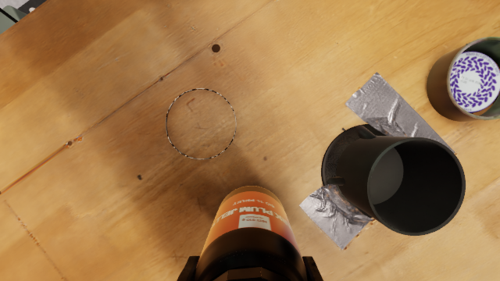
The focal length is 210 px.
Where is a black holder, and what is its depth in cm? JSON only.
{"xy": [363, 183], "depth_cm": 17.2}
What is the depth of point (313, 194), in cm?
23.5
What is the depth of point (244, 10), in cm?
22.9
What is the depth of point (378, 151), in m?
0.171
